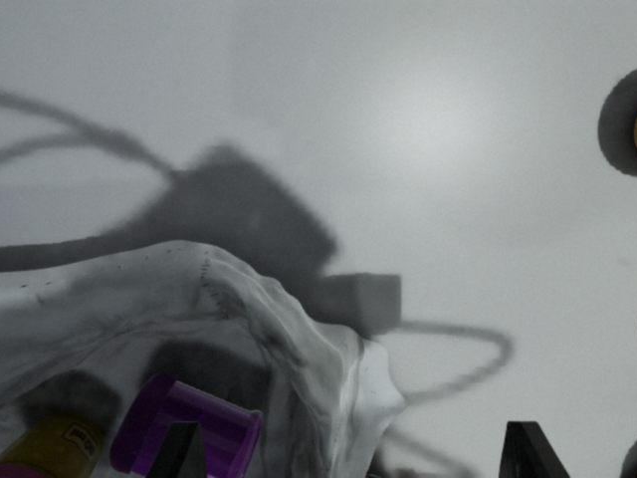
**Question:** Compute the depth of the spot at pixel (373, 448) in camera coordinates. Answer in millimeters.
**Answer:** Somewhere near 235 millimeters.

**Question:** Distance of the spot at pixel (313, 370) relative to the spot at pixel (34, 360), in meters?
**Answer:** 0.101 meters or so.

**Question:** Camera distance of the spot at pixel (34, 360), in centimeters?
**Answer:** Roughly 16.8 centimeters.

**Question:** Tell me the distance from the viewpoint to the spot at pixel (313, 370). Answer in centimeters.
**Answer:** The spot at pixel (313, 370) sits about 17.1 centimeters away.

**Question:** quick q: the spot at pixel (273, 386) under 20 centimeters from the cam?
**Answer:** No.

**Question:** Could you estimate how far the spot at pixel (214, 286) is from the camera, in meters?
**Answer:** Looks like 0.164 meters.

